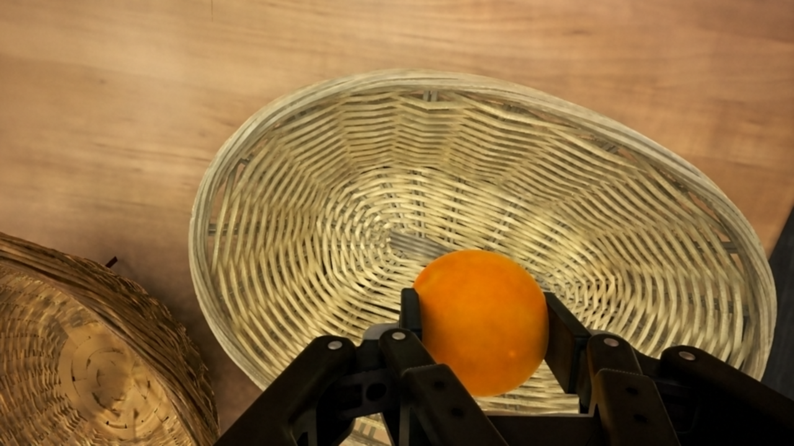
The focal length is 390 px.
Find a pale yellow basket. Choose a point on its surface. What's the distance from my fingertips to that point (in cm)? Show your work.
Where the fingertips would meet: pixel (474, 307), depth ≈ 16.6 cm
Pale yellow basket: pixel (382, 135), depth ≈ 16.2 cm
Forward = object depth - fingertip depth = 16.2 - 16.6 = -0.4 cm
Right of the fingertips ≈ -3.8 cm
Down from the fingertips ≈ -7.2 cm
Straight-line distance = sqrt(forward^2 + right^2 + down^2) = sqrt((-0.4)^2 + (-3.8)^2 + (-7.2)^2) = 8.2 cm
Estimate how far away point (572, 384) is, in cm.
12.8
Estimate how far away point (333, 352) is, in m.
0.108
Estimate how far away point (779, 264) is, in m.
1.237
